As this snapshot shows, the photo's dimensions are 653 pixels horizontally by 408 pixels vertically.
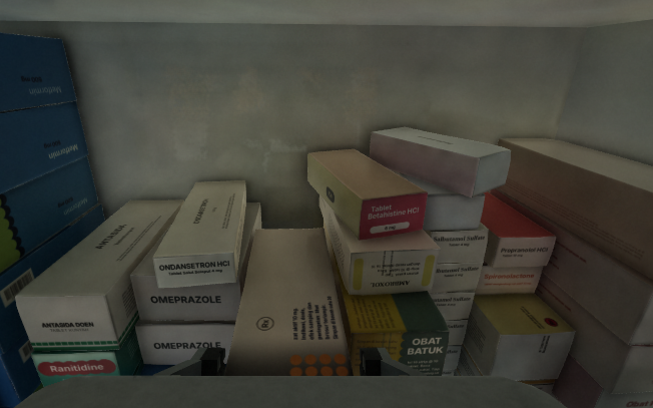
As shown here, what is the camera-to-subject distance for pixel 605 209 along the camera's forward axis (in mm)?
274

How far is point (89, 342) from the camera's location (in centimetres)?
24.0

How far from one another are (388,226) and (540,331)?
175 mm

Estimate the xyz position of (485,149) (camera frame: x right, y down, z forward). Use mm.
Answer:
(139, -50, 282)

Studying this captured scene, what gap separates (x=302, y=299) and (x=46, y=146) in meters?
0.287

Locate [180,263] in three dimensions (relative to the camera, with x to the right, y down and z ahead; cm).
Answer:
(-11.3, 4.4, 23.3)

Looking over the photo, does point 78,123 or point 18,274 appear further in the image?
point 78,123

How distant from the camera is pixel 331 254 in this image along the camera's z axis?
328mm

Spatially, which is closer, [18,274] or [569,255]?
[18,274]

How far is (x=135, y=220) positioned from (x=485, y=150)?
359mm

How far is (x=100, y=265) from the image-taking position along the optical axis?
254mm

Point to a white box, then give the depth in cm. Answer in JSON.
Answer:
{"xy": [515, 285], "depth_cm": 33.9}

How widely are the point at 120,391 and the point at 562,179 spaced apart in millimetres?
371

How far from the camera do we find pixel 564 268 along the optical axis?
31.0cm

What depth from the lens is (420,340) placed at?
0.760 ft

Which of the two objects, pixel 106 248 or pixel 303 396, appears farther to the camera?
pixel 106 248

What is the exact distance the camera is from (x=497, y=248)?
1.019ft

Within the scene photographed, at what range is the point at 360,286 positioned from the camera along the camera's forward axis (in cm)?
25.2
